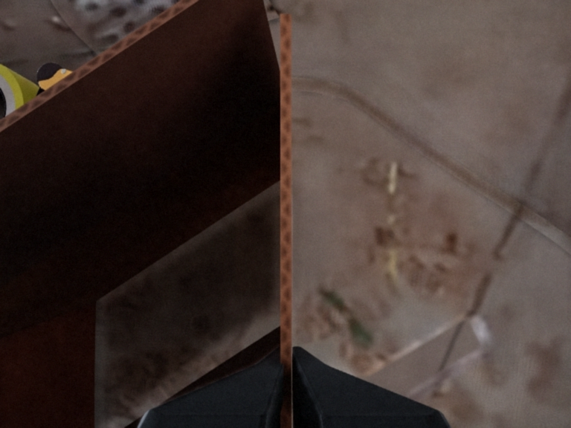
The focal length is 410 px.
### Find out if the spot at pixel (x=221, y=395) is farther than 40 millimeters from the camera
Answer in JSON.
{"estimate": true}

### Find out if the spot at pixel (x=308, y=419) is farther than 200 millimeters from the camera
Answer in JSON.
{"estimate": false}

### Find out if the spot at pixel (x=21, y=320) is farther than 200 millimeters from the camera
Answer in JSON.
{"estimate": true}

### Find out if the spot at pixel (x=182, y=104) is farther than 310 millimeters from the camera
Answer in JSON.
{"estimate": false}

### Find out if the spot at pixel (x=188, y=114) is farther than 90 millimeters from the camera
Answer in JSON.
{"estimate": true}

